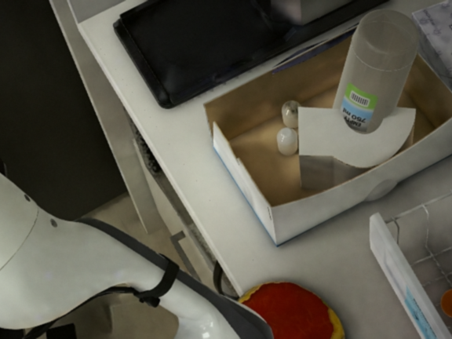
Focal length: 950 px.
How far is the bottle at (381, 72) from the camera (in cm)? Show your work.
Actual size ~ 8.8 cm
Edges: (346, 59), (405, 82)
Size in pixels = sqrt((405 - 346)**2 + (82 - 59)**2) = 63 px
Depth = focal length * actual size / size in pixels = 950 * 8.8 / 63 = 132.7 cm
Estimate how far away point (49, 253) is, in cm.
82.0
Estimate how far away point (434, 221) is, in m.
1.401
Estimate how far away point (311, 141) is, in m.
1.380
